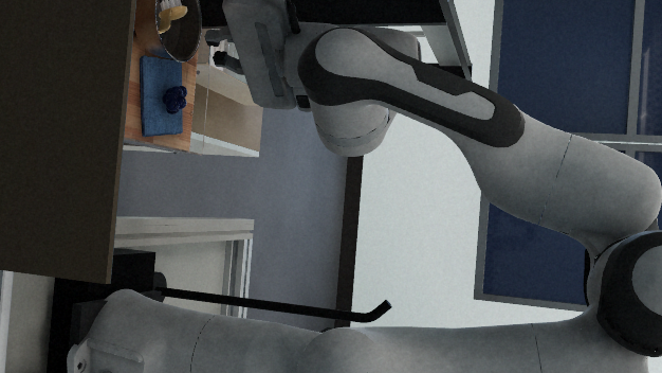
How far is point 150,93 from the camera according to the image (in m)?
0.85

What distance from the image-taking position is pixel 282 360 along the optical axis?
0.72 m

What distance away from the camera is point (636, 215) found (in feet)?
2.10

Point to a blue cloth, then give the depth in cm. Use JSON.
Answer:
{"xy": [158, 75], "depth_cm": 86.3}

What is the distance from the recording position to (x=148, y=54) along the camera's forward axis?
2.789 feet

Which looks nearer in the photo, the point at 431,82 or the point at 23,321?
the point at 431,82

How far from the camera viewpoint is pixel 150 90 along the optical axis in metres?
0.85

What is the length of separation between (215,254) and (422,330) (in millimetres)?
607

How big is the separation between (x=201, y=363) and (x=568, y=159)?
46.9cm

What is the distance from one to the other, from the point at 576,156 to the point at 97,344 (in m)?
0.59

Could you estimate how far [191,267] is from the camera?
3.611 feet

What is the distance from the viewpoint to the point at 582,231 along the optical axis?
0.67 metres

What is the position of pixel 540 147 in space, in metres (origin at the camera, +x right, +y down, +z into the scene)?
(0.226, -0.042, 0.662)

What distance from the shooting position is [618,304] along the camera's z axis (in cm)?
58.0

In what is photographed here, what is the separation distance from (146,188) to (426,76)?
1260mm

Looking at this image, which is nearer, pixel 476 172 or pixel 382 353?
pixel 382 353

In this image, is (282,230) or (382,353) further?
(282,230)

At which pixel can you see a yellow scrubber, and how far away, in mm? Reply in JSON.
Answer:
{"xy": [168, 14], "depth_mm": 841}

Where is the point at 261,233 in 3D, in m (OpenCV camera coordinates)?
(-0.290, 0.197, 2.565)
